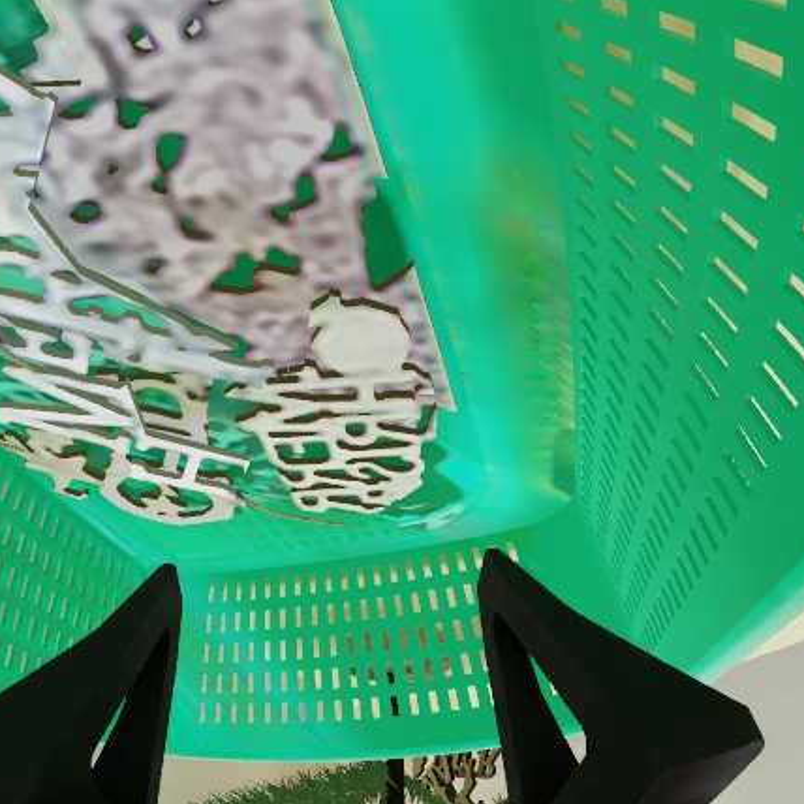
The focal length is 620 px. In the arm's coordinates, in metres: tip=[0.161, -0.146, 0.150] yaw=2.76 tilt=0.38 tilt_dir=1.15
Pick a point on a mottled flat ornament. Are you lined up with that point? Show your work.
Mottled flat ornament: pixel (231, 119)
Where the gripper would land: (330, 390)
Error right in the image ≈ -0.021 m
Error up in the image ≈ 0.083 m
Image right, in the arm's axes = (cos(yaw), sin(yaw)) = (cos(2.76), sin(2.76)) = (-0.928, 0.372)
Image up, in the arm's axes = (-sin(yaw), cos(yaw)) = (-0.372, -0.928)
Move = error right * image right + error up * image up = -0.021 * (-0.928, 0.372) + 0.083 * (-0.372, -0.928) = (-0.011, -0.085) m
Goal = tip + move = (0.161, -0.146) + (-0.011, -0.085) = (0.150, -0.231) m
Length of the move = sqrt((-0.011)^2 + (-0.085)^2) = 0.086 m
Lined up (within 0.02 m)? 0.086 >= 0.02, so no
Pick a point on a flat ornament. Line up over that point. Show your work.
Flat ornament: pixel (74, 463)
Where the gripper would land: (330, 390)
Error right in the image ≈ -0.089 m
Error up in the image ≈ -0.046 m
Image right, in the arm's axes = (cos(yaw), sin(yaw)) = (cos(2.76), sin(2.76)) = (-0.928, 0.372)
Image up, in the arm's axes = (-sin(yaw), cos(yaw)) = (-0.372, -0.928)
Move = error right * image right + error up * image up = -0.089 * (-0.928, 0.372) + (-0.046) * (-0.372, -0.928) = (0.100, 0.010) m
Goal = tip + move = (0.161, -0.146) + (0.100, 0.010) = (0.261, -0.136) m
Length of the move = sqrt(0.100^2 + 0.010^2) = 0.100 m
Lined up before the move (within 0.02 m)? 0.100 >= 0.02, so no
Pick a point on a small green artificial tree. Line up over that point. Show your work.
Small green artificial tree: pixel (369, 780)
Where the gripper would land: (330, 390)
Error right in the image ≈ 0.029 m
Error up in the image ≈ -0.252 m
Image right, in the arm's axes = (cos(yaw), sin(yaw)) = (cos(2.76), sin(2.76)) = (-0.928, 0.372)
Image up, in the arm's axes = (-sin(yaw), cos(yaw)) = (-0.372, -0.928)
Move = error right * image right + error up * image up = 0.029 * (-0.928, 0.372) + (-0.252) * (-0.372, -0.928) = (0.067, 0.245) m
Goal = tip + move = (0.161, -0.146) + (0.067, 0.245) = (0.228, 0.099) m
Length of the move = sqrt(0.067^2 + 0.245^2) = 0.254 m
Lined up before the move (within 0.02 m)? 0.254 >= 0.02, so no
